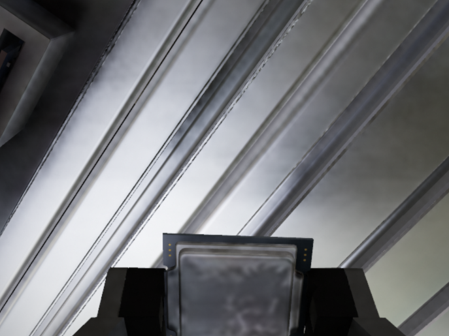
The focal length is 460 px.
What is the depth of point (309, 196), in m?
0.160
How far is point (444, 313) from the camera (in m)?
0.182
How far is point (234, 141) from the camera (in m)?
0.151
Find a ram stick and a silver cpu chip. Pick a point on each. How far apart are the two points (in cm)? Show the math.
Ram stick: pixel (3, 66), depth ≈ 10.6 cm
Silver cpu chip: pixel (260, 275), depth ≈ 11.2 cm
Gap across the image ≈ 7.8 cm
Depth gap = 11.2 − 10.6 = 0.6 cm
Straight-line distance = √(gap across the image² + depth gap²) = √(7.8² + 0.6²) = 7.8 cm
